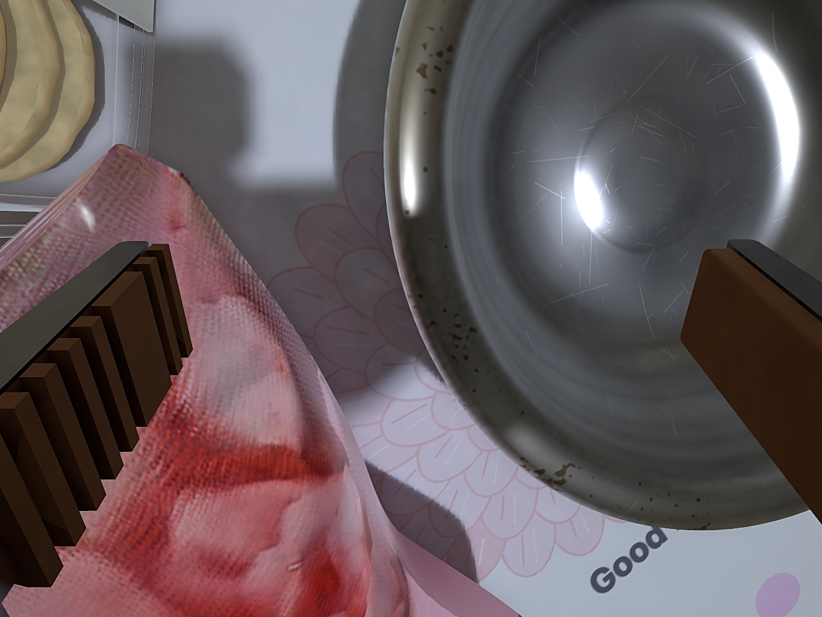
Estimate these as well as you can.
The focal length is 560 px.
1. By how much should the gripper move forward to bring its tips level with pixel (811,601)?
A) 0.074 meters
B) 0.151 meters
A
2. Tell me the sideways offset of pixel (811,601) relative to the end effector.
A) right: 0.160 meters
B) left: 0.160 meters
A
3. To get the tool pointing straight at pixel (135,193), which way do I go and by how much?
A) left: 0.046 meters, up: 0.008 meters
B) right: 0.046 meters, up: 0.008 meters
A
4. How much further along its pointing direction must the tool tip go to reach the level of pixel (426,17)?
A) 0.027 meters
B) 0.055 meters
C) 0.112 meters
B
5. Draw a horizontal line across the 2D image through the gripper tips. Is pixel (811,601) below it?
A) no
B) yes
B
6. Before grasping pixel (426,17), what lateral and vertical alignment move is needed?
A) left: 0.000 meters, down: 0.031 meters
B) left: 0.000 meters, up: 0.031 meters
B
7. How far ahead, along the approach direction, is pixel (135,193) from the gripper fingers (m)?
0.019 meters
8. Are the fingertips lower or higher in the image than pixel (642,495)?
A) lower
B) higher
B
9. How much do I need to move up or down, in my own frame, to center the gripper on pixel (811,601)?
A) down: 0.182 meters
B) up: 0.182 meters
A
